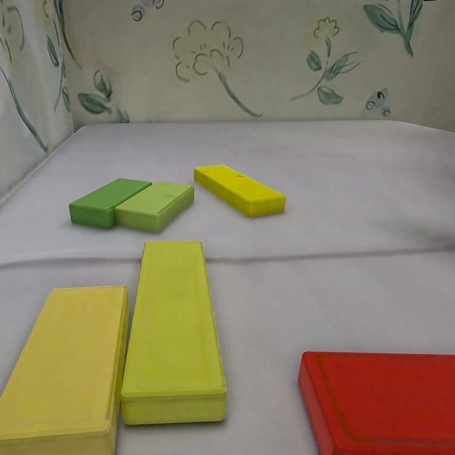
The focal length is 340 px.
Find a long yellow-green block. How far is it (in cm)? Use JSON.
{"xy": [195, 388], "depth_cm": 9.2}
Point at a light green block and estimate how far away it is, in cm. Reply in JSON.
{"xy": [137, 215], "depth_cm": 20.4}
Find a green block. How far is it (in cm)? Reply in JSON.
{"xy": [90, 205], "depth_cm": 20.8}
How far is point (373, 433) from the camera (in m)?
0.080
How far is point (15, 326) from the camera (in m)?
0.131
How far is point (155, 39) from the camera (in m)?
0.565
